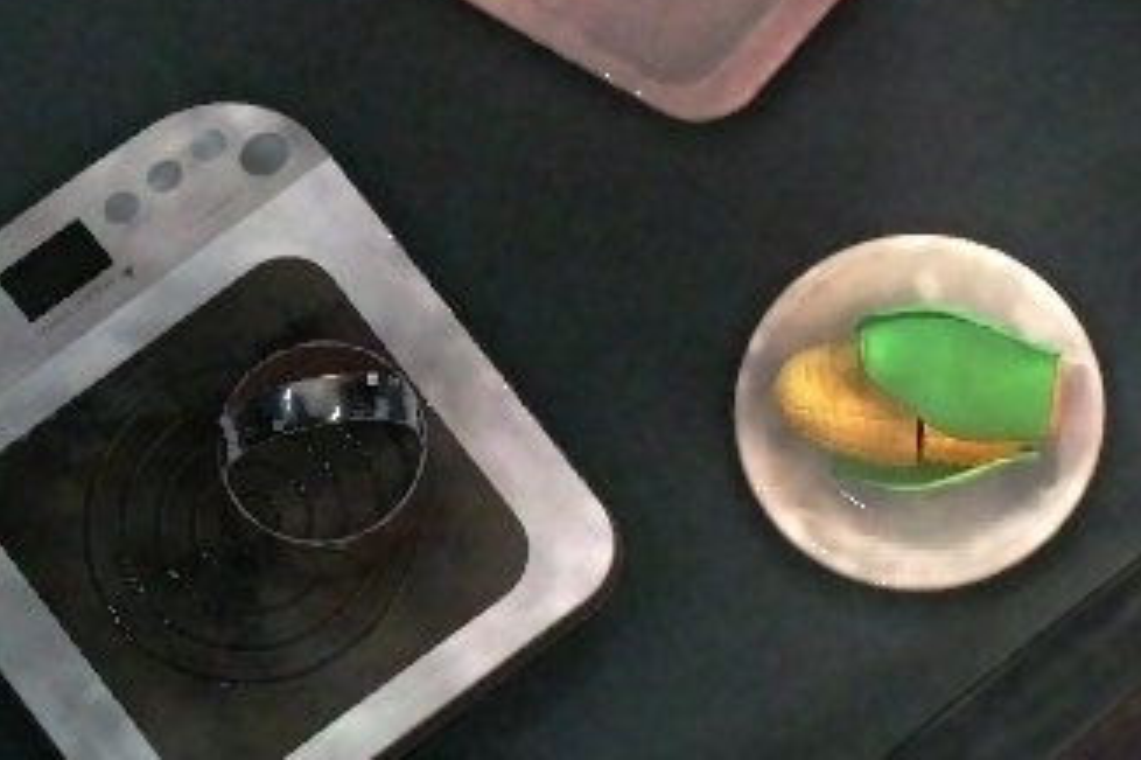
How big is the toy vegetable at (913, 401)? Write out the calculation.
Physical span ≈ 7.7 cm
Endpoints: (773, 401), (1064, 401)
Span in the image = 1064 − 773 = 291 px
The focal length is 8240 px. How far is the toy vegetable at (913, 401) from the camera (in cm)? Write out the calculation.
Distance from the camera = focal length × physical span ÷ span in the image = 8240 × 7.7 ÷ 291 = 218.0 cm
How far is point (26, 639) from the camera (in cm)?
218.0
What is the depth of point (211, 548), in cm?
218.6
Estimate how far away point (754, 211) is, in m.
2.246
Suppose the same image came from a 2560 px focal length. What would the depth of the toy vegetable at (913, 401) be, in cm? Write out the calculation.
Distance from the camera = focal length × physical span ÷ span in the image = 2560 × 7.7 ÷ 291 = 67.7 cm
